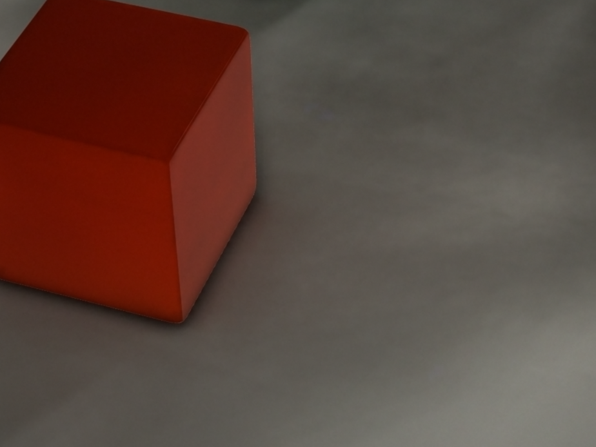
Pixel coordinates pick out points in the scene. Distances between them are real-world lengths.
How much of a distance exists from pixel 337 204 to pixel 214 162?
4.5 cm

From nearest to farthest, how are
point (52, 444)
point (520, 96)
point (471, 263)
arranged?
point (52, 444)
point (471, 263)
point (520, 96)

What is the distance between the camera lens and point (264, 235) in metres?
0.433

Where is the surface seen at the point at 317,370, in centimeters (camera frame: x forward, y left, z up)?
(40.1, -0.4, -3.3)

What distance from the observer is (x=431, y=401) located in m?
0.393

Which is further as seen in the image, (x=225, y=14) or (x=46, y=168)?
(x=225, y=14)

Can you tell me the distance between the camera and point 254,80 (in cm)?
47.5

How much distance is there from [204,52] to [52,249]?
5.6 cm

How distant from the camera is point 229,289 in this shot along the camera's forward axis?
16.52 inches

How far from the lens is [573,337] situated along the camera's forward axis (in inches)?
16.00

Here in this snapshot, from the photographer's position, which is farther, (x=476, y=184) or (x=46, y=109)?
(x=476, y=184)

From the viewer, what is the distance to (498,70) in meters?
0.476

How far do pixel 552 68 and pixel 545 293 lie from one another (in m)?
0.083

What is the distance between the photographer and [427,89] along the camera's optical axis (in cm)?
47.1

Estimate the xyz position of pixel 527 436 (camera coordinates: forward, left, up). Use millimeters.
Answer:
(386, -49, -45)

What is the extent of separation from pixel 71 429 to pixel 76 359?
20 mm

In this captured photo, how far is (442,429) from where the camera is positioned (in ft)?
1.272

